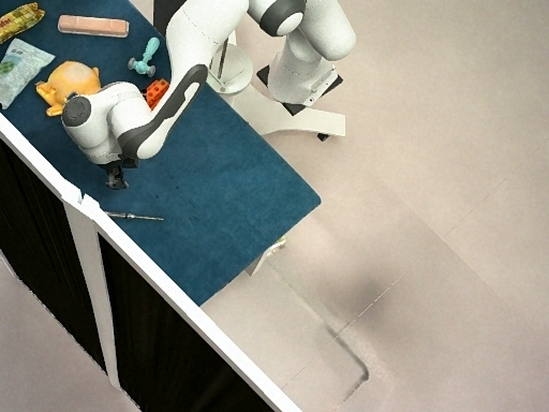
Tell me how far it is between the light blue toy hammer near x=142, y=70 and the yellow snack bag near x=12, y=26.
Approx. 0.4 m.
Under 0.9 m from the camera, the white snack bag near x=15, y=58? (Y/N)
N.
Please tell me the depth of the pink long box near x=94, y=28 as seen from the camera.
Approx. 2.0 m.
